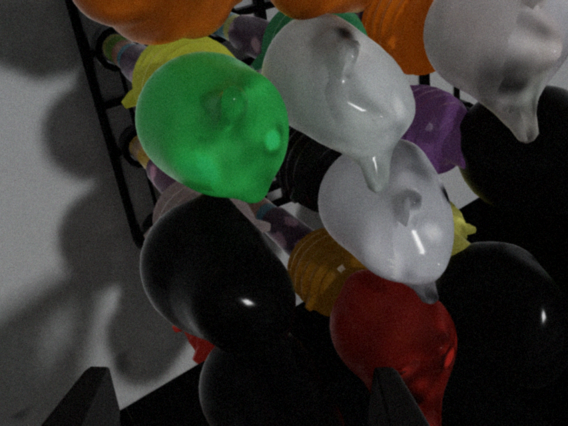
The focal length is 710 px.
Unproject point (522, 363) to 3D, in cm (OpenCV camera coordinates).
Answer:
(6.9, 4.3, 20.3)

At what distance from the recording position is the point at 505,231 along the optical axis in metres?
1.09

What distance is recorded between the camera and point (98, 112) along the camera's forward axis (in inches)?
9.39

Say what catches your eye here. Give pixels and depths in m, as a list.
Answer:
- black grid rack [77,25]: 0.223 m

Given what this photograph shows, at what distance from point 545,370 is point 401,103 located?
0.10 m

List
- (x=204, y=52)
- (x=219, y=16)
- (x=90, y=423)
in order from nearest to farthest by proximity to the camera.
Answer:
(x=90, y=423) → (x=219, y=16) → (x=204, y=52)

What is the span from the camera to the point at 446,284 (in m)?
0.22

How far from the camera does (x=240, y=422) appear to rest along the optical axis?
0.18 meters

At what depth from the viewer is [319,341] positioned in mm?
1054

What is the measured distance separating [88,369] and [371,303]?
10.8cm

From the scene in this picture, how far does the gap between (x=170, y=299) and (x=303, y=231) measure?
86 mm

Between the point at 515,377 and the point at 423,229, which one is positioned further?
the point at 515,377

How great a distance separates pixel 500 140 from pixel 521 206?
2.1 cm

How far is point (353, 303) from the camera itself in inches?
8.01

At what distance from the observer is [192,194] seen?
0.19m

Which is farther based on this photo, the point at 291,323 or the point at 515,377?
the point at 515,377

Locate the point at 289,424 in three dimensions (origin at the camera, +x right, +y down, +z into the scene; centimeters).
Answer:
(0.1, 5.1, 17.1)

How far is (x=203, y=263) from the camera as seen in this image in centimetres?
15.5
